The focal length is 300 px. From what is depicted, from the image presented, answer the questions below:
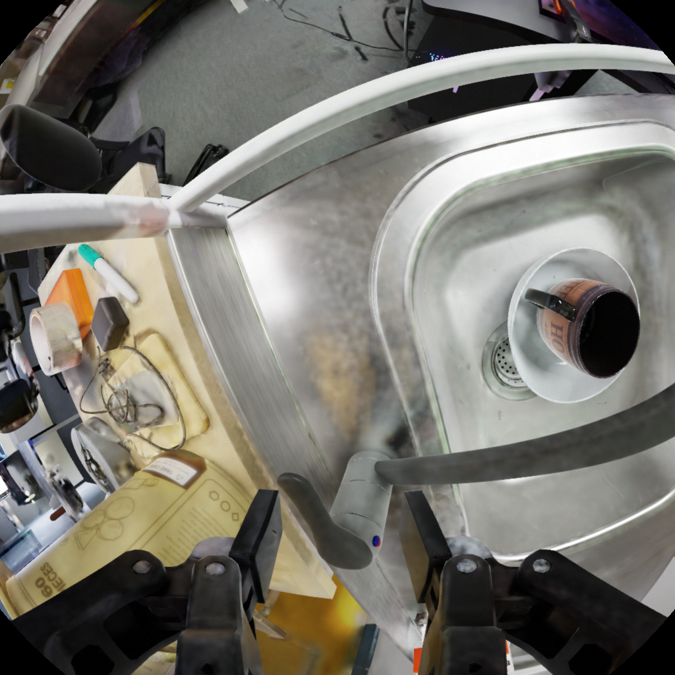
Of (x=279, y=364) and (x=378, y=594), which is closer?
(x=279, y=364)

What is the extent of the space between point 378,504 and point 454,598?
0.168 metres

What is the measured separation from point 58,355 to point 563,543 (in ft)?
2.184

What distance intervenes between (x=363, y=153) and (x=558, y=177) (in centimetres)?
16.9

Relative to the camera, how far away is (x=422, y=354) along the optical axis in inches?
8.45

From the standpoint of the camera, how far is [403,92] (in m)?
0.120

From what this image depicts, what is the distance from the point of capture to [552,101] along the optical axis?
5.15 inches

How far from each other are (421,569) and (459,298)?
315mm

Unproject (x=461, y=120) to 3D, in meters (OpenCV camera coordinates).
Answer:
(0.088, -0.153, 0.159)

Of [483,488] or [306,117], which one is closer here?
[306,117]

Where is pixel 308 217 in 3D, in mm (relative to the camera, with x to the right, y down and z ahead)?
(-22, -89, 210)

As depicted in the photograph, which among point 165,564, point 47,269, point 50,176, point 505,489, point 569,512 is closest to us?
point 165,564

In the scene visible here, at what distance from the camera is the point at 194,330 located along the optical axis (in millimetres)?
281

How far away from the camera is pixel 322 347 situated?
0.775 ft

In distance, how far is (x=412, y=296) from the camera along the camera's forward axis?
0.679 ft

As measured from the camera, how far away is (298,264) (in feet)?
0.728

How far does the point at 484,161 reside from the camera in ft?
0.531
